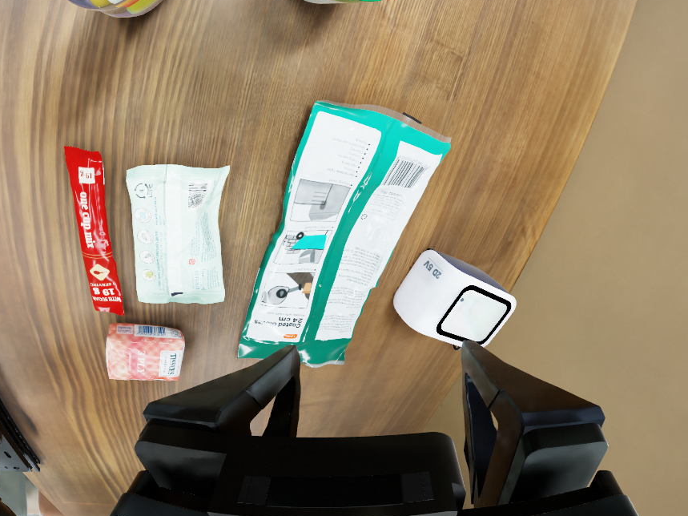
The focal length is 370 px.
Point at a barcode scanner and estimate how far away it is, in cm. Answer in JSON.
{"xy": [455, 313], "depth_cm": 45.9}
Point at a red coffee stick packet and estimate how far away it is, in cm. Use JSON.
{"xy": [105, 289], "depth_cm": 24.8}
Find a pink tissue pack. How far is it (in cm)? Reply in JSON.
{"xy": [134, 343], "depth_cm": 27.1}
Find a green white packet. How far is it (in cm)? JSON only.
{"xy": [342, 187], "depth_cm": 31.6}
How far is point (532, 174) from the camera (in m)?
0.46
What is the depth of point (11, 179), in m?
0.17
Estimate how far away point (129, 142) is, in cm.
21.4
